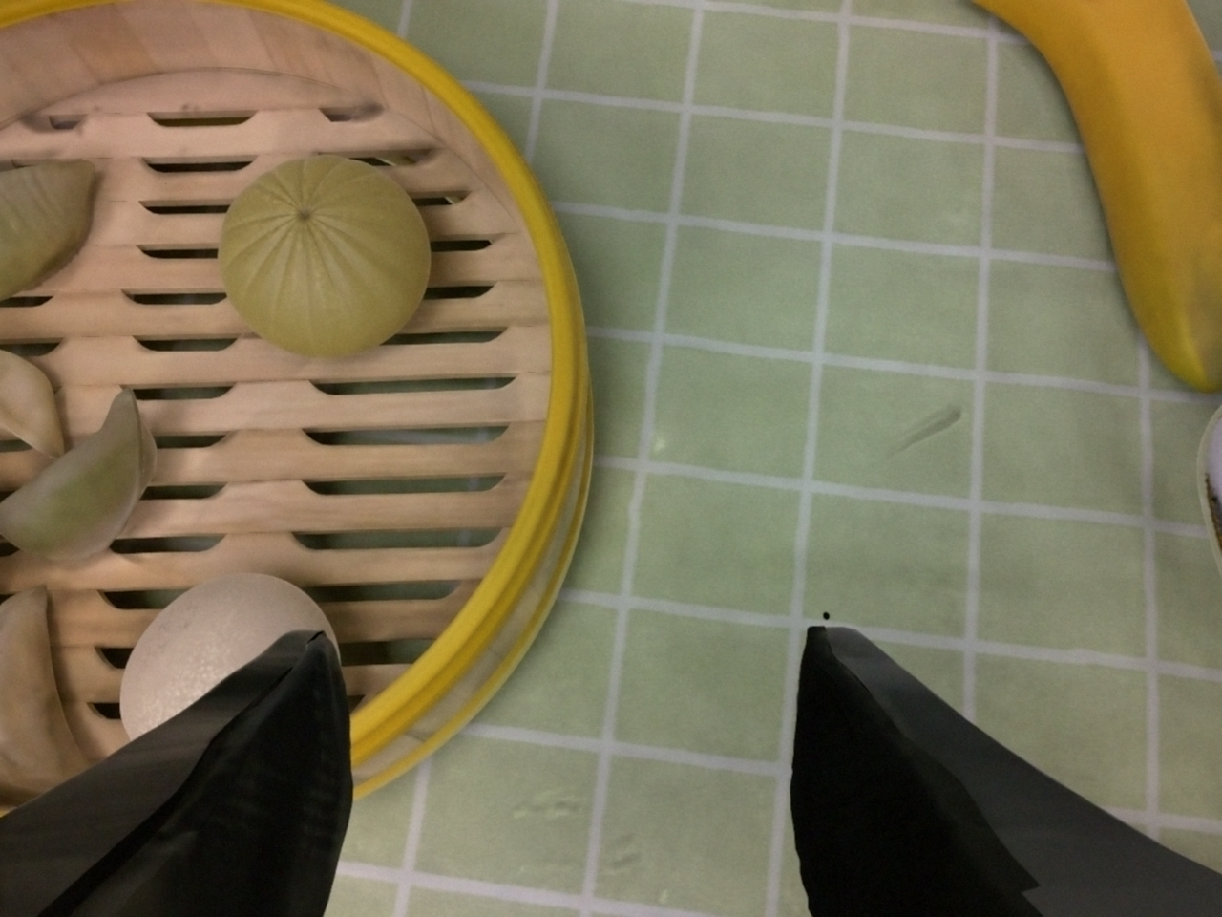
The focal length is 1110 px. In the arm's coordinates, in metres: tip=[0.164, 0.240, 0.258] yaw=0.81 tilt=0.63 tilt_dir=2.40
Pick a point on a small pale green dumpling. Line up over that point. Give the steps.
Small pale green dumpling: pixel (99, 508)
Where the gripper would land: (612, 745)
Error right in the picture ≈ -0.124 m
Error up in the picture ≈ 0.055 m
Picture right, in the arm's axes = (cos(yaw), sin(yaw)) = (cos(0.81), sin(0.81)) = (0.689, 0.724)
Picture up, in the arm's axes = (-sin(yaw), cos(yaw)) = (-0.724, 0.689)
Move = error right * picture right + error up * picture up = -0.124 * (0.689, 0.724) + 0.055 * (-0.724, 0.689) = (-0.125, -0.052) m
New position = tip + move = (0.164, 0.240) + (-0.125, -0.052) = (0.039, 0.188) m
Distance to move = sqrt((-0.125)^2 + (-0.052)^2) = 0.135 m
Lined up to begin with (within 0.02 m)? 0.135 >= 0.02, so no
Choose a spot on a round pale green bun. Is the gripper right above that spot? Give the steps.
Round pale green bun: pixel (348, 277)
Where the gripper would land: (612, 745)
Error right in the picture ≈ -0.062 m
Error up in the picture ≈ 0.108 m
Picture right, in the arm's axes = (cos(yaw), sin(yaw)) = (cos(0.81), sin(0.81)) = (0.689, 0.724)
Picture up, in the arm's axes = (-sin(yaw), cos(yaw)) = (-0.724, 0.689)
Move = error right * picture right + error up * picture up = -0.062 * (0.689, 0.724) + 0.108 * (-0.724, 0.689) = (-0.121, 0.030) m
New position = tip + move = (0.164, 0.240) + (-0.121, 0.030) = (0.043, 0.270) m
Distance to move = sqrt((-0.121)^2 + 0.030^2) = 0.125 m
Lined up (within 0.02 m)? 0.125 >= 0.02, so no
